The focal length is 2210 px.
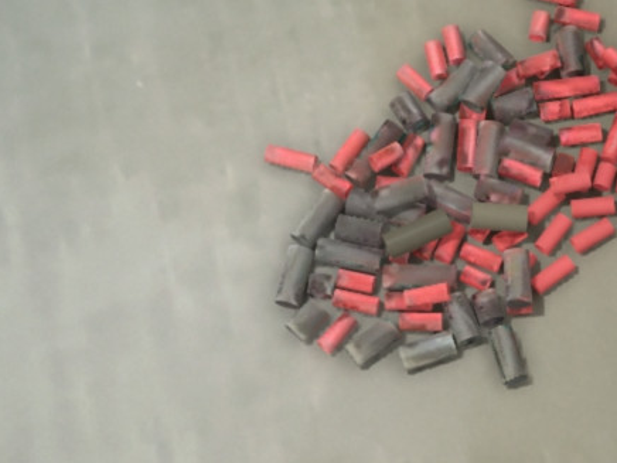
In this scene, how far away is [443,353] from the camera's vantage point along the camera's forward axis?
954 millimetres

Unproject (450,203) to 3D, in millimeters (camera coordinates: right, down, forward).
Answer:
(63, -12, 973)

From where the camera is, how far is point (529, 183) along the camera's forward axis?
38.34 inches

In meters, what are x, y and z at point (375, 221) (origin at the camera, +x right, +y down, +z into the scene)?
(0.030, -0.004, 0.977)

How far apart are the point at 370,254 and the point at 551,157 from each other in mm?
90

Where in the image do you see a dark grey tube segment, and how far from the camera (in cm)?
(367, 228), 97.3 cm

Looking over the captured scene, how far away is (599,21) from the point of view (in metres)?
1.001

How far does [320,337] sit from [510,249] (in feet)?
0.299

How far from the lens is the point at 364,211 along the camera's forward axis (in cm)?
97.8

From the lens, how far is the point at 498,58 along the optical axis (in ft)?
3.248

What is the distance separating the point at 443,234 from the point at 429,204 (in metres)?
0.021

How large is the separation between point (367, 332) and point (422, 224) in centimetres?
5.3

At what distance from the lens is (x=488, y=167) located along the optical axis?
38.40 inches

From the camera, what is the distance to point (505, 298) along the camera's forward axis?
952 millimetres

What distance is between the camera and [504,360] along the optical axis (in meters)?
0.948
